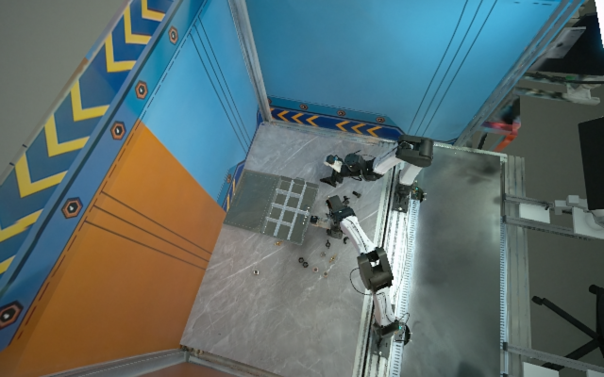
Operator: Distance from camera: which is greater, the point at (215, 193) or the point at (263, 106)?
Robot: point at (263, 106)
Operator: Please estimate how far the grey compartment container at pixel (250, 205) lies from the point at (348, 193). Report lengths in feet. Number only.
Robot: 1.6
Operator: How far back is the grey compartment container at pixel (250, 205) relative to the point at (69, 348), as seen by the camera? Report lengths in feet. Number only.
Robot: 2.5
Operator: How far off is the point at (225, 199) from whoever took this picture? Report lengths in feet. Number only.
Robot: 4.6
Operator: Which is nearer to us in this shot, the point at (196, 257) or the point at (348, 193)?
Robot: point at (196, 257)
